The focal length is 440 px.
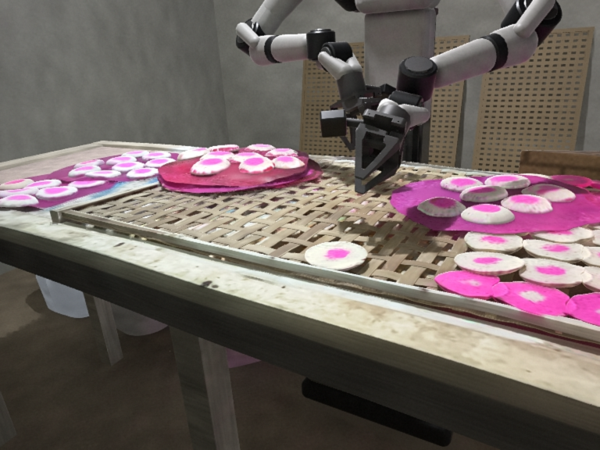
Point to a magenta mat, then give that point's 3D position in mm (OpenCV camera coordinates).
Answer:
(65, 172), at (-656, -147, 1232)

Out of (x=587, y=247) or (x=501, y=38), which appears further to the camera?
(x=501, y=38)

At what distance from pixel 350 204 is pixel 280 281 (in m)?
0.295

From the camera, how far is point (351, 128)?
974mm

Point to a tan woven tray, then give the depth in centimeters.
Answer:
(362, 281), 54.0 centimeters

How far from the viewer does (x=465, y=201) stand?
31.93 inches

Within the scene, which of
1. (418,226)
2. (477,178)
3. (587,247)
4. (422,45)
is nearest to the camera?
(587,247)

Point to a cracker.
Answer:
(500, 265)

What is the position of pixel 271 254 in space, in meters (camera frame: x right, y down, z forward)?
(-0.042, 0.043, 0.643)

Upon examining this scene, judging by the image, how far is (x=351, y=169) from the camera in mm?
1070

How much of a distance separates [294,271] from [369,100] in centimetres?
42.7

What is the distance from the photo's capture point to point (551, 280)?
51.1cm

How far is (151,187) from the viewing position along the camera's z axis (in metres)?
0.975

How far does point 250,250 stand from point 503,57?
1.842 feet

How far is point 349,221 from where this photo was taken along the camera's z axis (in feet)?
2.436

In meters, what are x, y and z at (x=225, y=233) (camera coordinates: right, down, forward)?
(-0.122, 0.013, 0.722)

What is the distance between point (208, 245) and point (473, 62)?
1.790 ft

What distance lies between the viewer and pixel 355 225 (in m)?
0.728

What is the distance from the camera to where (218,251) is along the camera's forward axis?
25.20 inches

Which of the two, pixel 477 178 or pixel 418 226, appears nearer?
pixel 418 226
